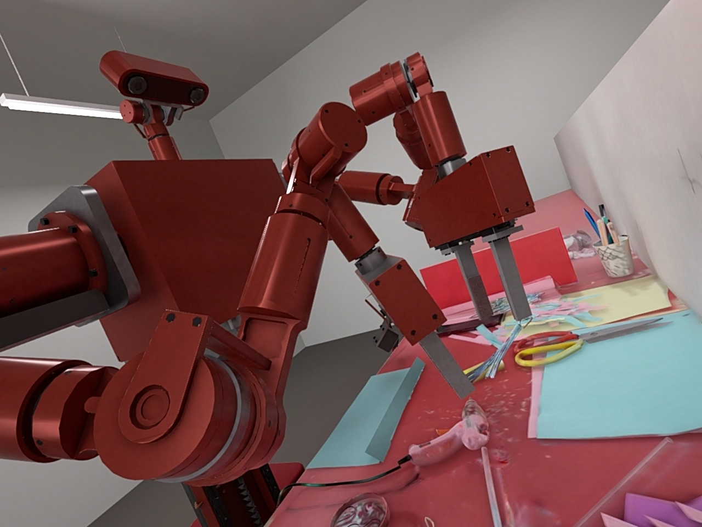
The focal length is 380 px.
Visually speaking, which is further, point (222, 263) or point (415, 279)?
point (222, 263)

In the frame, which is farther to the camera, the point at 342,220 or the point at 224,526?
the point at 224,526

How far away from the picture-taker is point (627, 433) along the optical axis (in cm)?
41.8

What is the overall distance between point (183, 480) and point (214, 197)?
0.423m

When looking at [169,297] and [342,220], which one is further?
[169,297]

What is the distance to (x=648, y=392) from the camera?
0.464 metres

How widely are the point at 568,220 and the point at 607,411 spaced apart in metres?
1.472

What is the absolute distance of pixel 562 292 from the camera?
0.906 metres

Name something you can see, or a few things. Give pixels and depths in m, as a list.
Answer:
- white cup (620,259): 0.848 m
- blue tassel (502,347): 0.447 m
- clear glue rod (602,503): 0.351 m
- pink sheet (532,422): 0.501 m
- pink glue gun (419,457): 0.496 m

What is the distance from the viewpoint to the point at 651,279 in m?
0.783

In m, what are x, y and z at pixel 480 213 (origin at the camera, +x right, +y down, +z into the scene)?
(0.139, -0.053, 0.406)

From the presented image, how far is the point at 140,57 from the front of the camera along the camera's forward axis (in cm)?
53.5

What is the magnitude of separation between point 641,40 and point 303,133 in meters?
0.379

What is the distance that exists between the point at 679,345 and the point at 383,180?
535 millimetres

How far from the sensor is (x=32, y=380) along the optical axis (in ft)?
0.791

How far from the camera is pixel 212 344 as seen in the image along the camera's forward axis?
0.230 metres

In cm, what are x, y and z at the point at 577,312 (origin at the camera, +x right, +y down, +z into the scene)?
(44.6, 9.7, 74.4)

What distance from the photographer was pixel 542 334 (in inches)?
28.04
